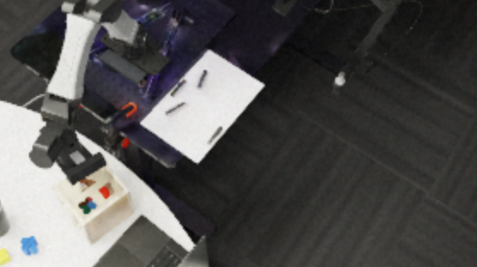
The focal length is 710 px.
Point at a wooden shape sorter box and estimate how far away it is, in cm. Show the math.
Pixel: (118, 209)
Endpoints: (69, 217), (119, 178)
Span in the image = √((119 - 69)² + (217 - 178)²) = 63 px
Physical span ≈ 15.1 cm
Depth = focal length · physical span / span in the image = 710 · 15.1 / 63 = 170.2 cm
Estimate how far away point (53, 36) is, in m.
2.03
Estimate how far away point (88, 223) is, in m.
1.74
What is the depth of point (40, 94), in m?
2.87
